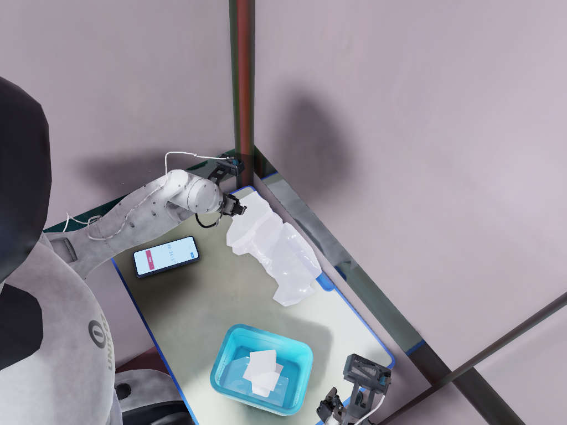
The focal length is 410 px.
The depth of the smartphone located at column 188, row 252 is 108.4 cm.
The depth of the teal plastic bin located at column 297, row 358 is 91.2 cm.
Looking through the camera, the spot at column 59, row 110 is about 74.4 cm away.
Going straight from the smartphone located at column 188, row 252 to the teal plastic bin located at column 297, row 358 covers 40.1 cm.
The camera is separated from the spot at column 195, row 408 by 86.6 cm.
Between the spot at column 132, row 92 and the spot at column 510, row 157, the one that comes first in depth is the spot at column 510, row 157.
